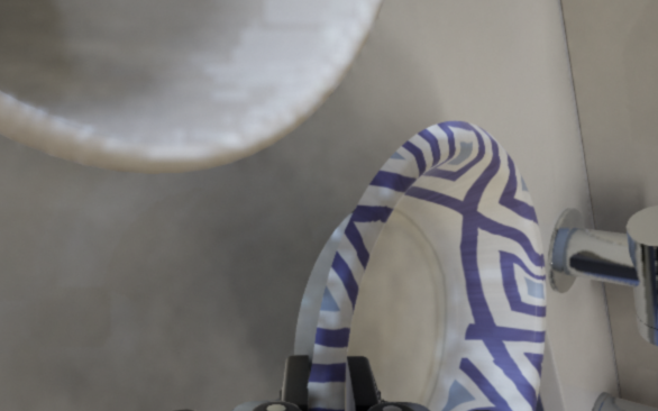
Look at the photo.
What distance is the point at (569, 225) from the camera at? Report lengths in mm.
477 millimeters

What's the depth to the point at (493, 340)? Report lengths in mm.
288 millimeters

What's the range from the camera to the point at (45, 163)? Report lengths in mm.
185 millimeters

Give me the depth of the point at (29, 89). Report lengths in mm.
111 millimeters

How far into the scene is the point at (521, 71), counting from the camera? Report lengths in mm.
401 millimeters

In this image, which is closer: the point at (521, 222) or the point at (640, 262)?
the point at (521, 222)

